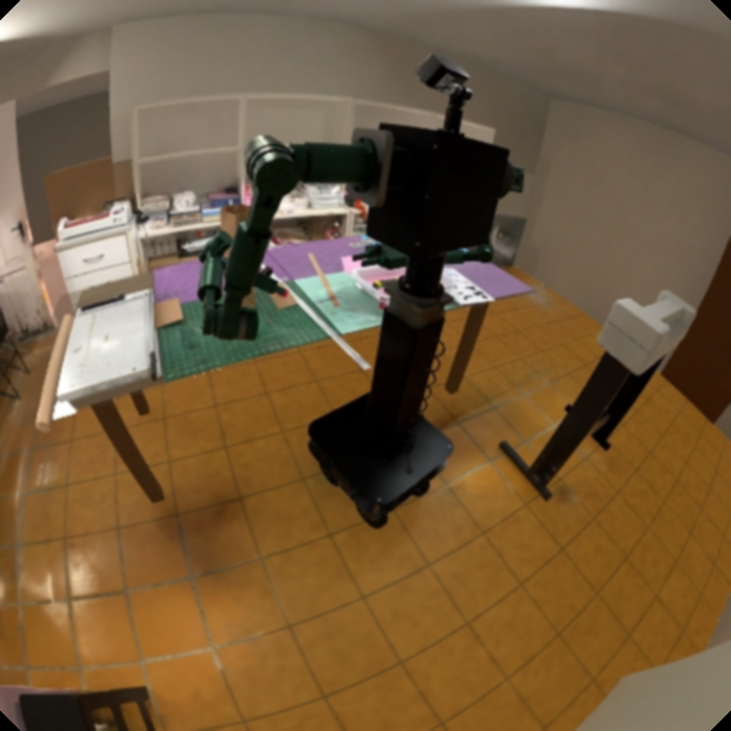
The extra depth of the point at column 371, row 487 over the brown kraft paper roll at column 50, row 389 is 0.46m.
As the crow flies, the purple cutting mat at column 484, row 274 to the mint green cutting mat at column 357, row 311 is 0.88m.
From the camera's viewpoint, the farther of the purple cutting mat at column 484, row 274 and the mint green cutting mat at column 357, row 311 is the purple cutting mat.
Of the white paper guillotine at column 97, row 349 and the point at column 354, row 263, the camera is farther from the point at column 354, row 263.
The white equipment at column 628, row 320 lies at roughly 1.01m from the camera.
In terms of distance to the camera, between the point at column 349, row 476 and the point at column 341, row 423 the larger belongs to the point at column 341, row 423.
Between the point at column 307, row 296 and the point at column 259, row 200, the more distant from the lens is the point at column 307, row 296.
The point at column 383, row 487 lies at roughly 1.21m from the camera.
